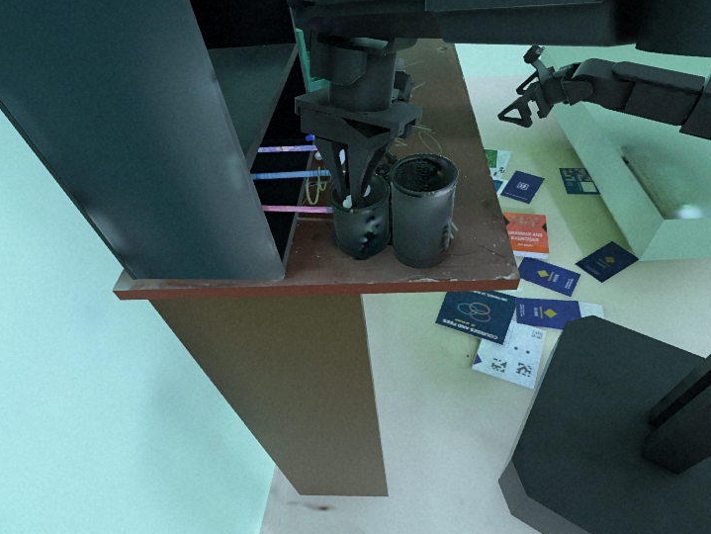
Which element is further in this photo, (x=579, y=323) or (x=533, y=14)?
(x=579, y=323)

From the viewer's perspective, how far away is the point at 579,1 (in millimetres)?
129

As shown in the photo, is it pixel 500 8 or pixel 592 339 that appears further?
pixel 592 339

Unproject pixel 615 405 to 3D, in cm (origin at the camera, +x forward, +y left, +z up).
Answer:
(110.2, -69.6, -37.2)

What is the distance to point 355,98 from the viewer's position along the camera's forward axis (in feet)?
1.145

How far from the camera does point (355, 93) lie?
13.65 inches

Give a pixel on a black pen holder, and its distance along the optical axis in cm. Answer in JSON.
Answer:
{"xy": [407, 226], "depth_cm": 40.4}

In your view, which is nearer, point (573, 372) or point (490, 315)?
point (573, 372)

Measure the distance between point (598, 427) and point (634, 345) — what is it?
30.0 cm

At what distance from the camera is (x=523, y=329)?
1.567 metres

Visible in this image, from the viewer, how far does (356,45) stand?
32.3 cm

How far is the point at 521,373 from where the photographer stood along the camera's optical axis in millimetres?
1453

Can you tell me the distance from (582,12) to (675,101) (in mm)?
826

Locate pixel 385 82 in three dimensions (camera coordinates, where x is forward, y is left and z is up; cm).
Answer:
(34.8, -2.5, 15.4)

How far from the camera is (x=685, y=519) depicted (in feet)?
3.025

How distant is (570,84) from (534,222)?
113.4cm

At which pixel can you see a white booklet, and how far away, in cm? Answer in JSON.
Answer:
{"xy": [528, 347], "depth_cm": 151.6}

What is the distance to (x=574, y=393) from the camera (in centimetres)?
113.6

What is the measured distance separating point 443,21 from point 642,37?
83mm
